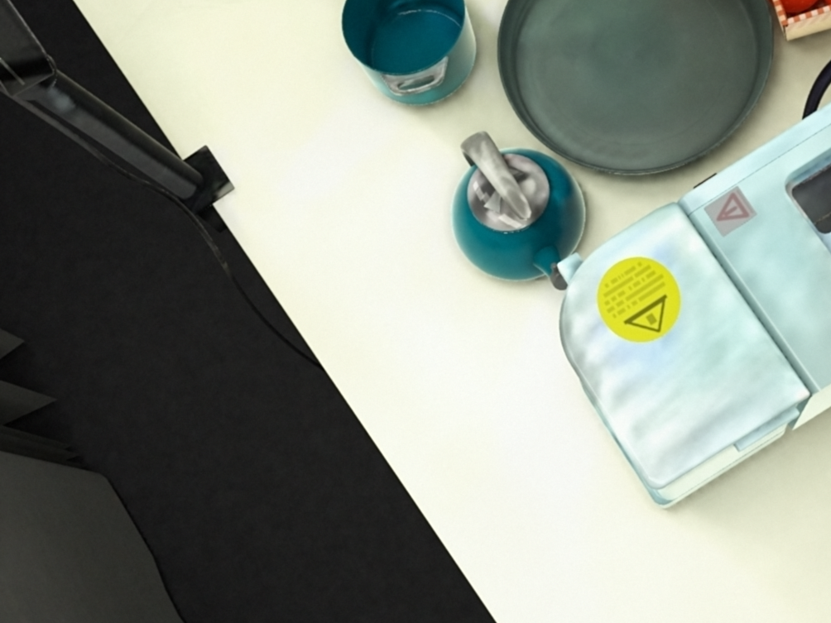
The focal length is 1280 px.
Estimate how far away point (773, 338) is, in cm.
91.6
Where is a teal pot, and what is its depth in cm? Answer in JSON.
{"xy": [409, 4], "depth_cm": 122.4}
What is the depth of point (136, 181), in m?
1.07
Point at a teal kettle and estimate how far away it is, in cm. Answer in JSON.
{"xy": [508, 255], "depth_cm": 110.9}
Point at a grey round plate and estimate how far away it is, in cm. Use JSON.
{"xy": [689, 44], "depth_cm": 118.2}
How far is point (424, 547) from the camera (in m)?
1.90
